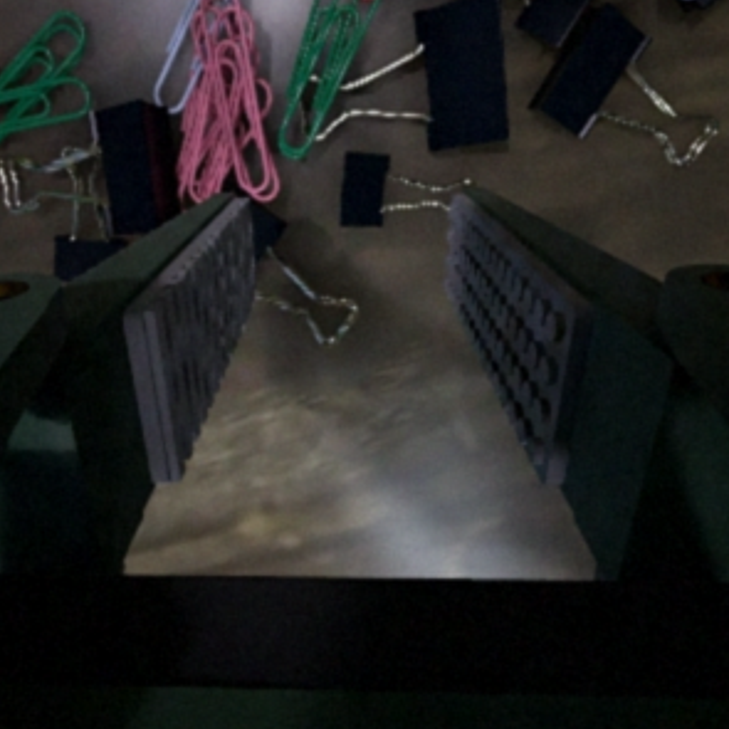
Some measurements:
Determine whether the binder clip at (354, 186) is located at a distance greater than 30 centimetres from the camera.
no
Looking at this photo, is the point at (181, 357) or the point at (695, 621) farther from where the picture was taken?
The point at (181, 357) is the farther one.
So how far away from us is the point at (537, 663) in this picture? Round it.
Its depth is about 2 centimetres.
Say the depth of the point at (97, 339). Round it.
Approximately 5 centimetres.
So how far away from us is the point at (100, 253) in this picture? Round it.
16 centimetres or so.
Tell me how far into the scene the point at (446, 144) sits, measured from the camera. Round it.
Depth: 14 centimetres.
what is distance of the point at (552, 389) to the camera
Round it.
That's 6 centimetres.
